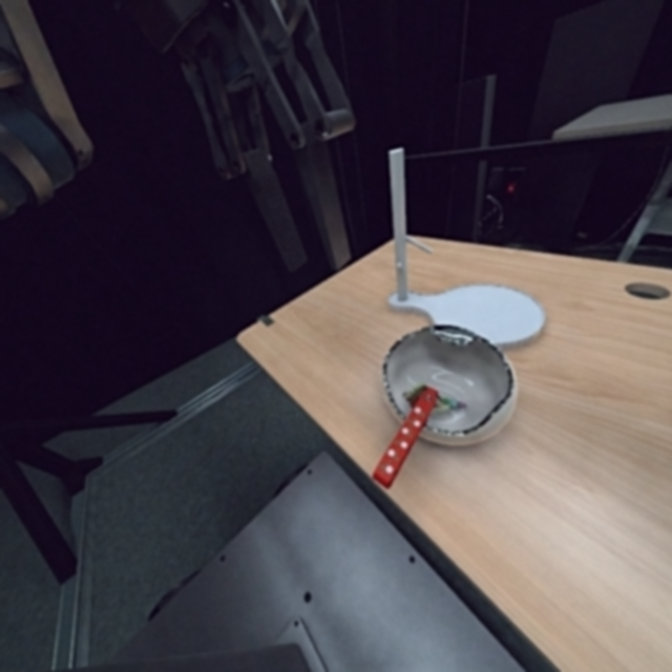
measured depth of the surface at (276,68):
112.6cm
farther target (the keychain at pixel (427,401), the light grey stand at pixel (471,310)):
The light grey stand
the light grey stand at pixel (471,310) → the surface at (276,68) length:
145.4cm
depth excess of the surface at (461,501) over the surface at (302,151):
9.7cm
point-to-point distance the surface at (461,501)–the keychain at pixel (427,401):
9.9cm
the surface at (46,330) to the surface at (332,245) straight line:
166.6cm
